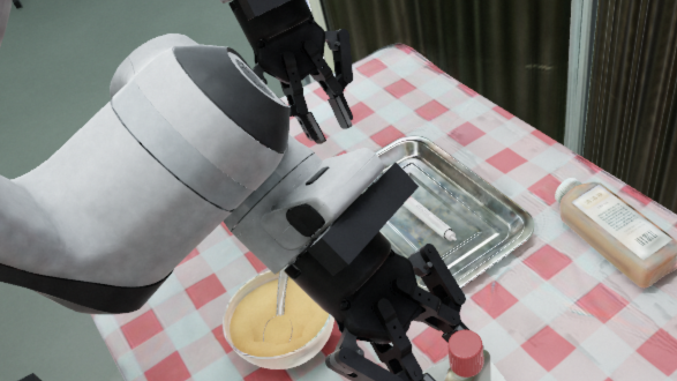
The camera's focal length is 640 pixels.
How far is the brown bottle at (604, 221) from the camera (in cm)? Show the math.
Actual size ≈ 14.5 cm
Endpoints: (567, 192), (669, 272)
Size in the image = √((669 - 567)² + (272 - 192)²) = 130 px
Depth = focal length · actual size / size in the image = 640 · 14.5 / 130 = 71.4 cm
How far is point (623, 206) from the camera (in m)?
0.718
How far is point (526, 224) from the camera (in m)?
0.745
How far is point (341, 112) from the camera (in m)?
0.728
